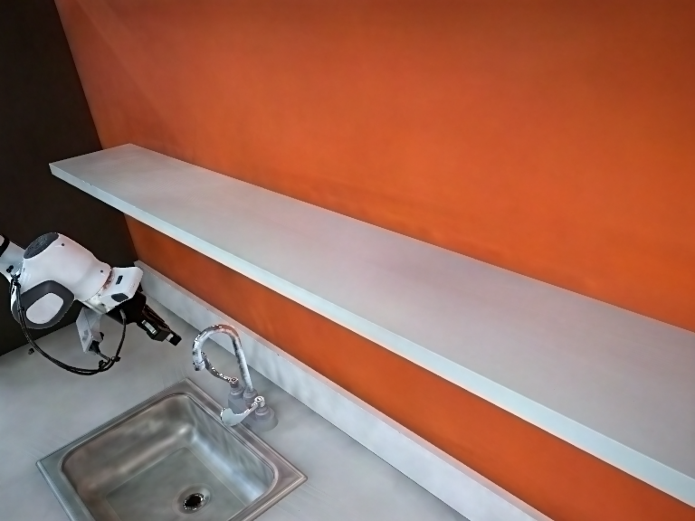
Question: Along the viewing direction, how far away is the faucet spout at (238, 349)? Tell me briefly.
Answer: Looks like 50.5 in.

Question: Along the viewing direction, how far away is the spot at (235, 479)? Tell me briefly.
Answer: Looks like 52.8 in.

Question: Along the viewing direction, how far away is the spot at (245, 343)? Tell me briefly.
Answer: Looks like 58.4 in.

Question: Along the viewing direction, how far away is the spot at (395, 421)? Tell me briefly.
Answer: Looks like 44.7 in.

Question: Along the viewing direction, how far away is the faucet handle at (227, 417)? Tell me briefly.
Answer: Looks like 48.3 in.

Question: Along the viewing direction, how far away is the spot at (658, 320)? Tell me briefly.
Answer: Looks like 25.5 in.

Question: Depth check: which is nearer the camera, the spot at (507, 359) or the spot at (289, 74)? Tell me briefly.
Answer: Should be the spot at (507, 359).

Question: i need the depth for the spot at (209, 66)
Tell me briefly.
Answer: The spot at (209, 66) sits about 44.5 in away.

